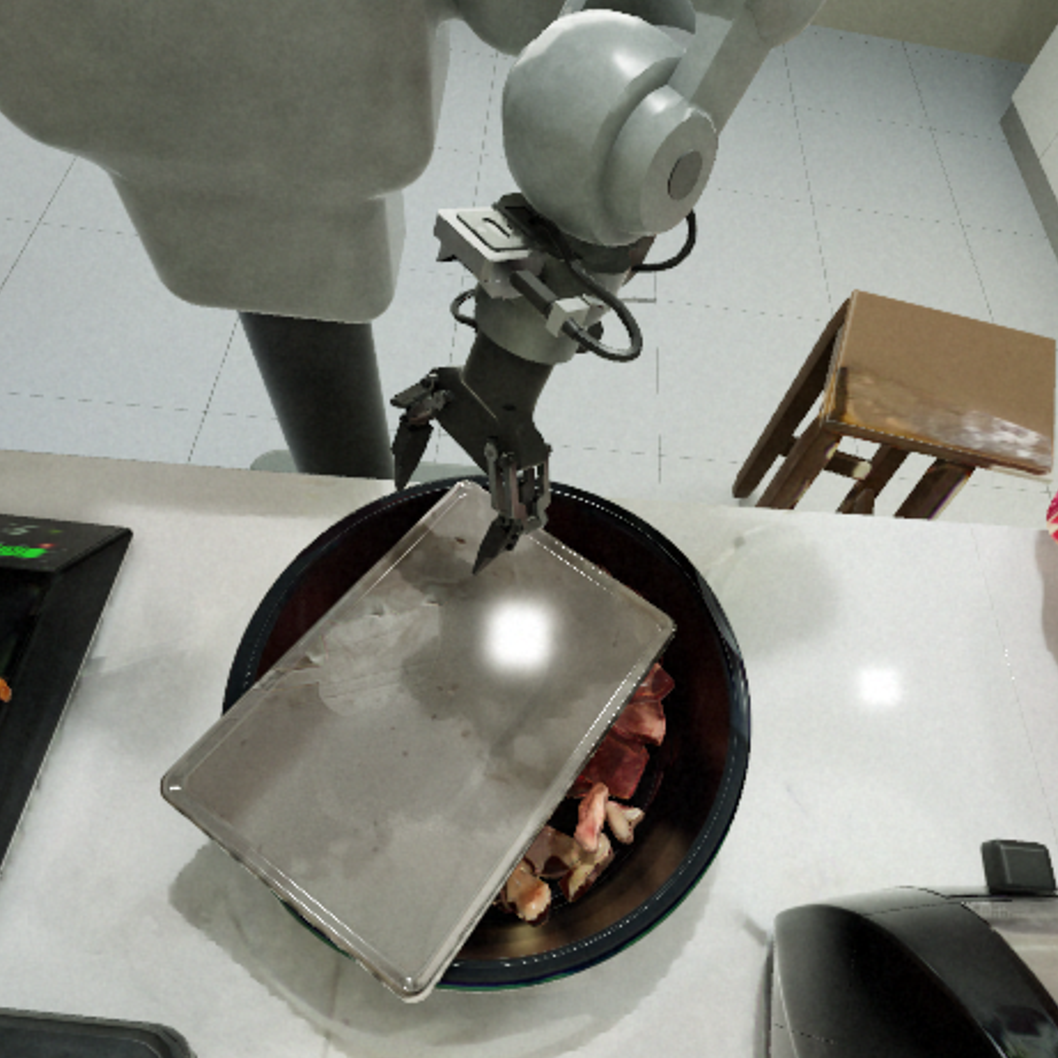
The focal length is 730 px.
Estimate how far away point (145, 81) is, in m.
0.472
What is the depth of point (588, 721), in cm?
54.5
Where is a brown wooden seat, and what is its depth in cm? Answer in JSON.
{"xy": [905, 400], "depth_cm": 110.0}
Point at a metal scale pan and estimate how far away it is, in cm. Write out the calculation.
Position in the image: (549, 650)
Edge pixels: (284, 899), (574, 550)
Apparent span = √((574 - 284)² + (899 - 550)²) = 454 px
True span ≈ 31.8 cm
Distance = focal length · true span / apparent span = 730 · 31.8 / 454 = 51.1 cm
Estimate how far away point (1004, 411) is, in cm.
112.1
